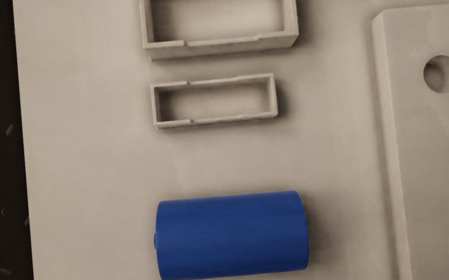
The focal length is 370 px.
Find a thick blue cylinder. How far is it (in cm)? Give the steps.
Location: (183, 237)
Edge pixels: (153, 242), (307, 229)
Size in pixels = √((307 − 153)² + (242 − 229)²) = 155 px
Physical size ≈ 5.8 cm
Depth = focal length × physical size / size in pixels = 370 × 5.8 / 155 = 13.8 cm
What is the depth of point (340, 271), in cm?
17.4
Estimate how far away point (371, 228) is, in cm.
17.5
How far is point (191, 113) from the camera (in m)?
0.175
